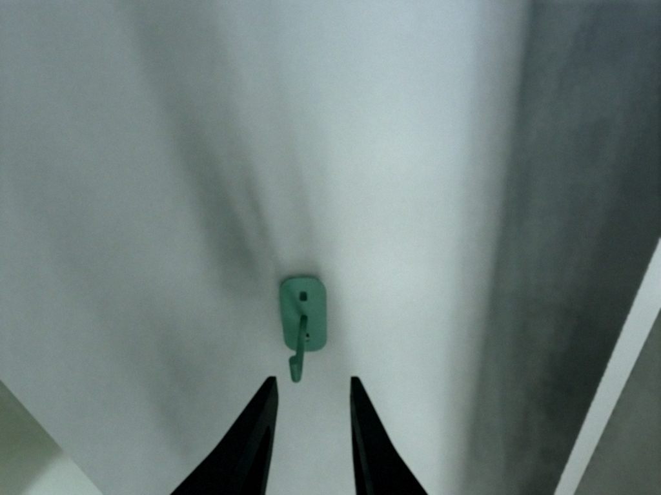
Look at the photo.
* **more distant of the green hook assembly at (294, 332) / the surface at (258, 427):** the green hook assembly at (294, 332)
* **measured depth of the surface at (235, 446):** 6.3 cm
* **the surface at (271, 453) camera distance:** 8.8 cm
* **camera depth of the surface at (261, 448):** 8.2 cm
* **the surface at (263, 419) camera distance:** 7.8 cm
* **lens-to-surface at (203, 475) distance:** 5.5 cm
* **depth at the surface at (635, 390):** 13.8 cm
